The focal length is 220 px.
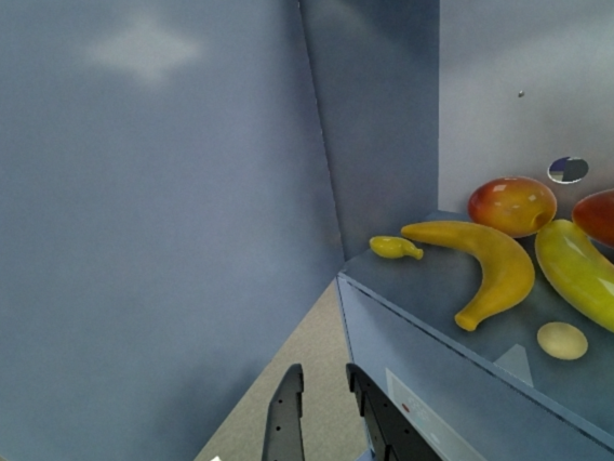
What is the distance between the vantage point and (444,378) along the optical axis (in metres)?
0.200

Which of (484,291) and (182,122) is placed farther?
(484,291)

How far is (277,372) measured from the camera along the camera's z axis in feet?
4.823

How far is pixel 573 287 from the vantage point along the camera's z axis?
6.73 inches

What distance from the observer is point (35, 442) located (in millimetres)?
77

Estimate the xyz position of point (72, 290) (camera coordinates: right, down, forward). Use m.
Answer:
(-0.096, 0.024, 0.082)

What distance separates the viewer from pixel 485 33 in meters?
0.262

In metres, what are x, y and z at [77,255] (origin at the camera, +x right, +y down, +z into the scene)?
(-0.095, 0.010, 0.083)

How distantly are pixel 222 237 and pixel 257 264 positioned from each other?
0.126ft

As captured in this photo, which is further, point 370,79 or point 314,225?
point 370,79

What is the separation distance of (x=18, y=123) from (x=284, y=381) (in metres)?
0.141

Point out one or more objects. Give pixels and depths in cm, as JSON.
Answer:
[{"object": "ripe banana", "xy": [506, 268], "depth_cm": 19.2}, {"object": "beige toy food", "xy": [566, 346], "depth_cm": 14.4}, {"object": "small yellow toy fruit", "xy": [400, 248], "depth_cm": 27.2}]

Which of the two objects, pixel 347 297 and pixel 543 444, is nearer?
pixel 543 444

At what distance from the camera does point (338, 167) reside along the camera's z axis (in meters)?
0.260

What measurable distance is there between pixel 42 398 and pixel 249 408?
5.244ft

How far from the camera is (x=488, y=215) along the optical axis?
0.858 feet

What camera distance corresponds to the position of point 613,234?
20.7 centimetres

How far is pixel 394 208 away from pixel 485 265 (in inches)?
5.52
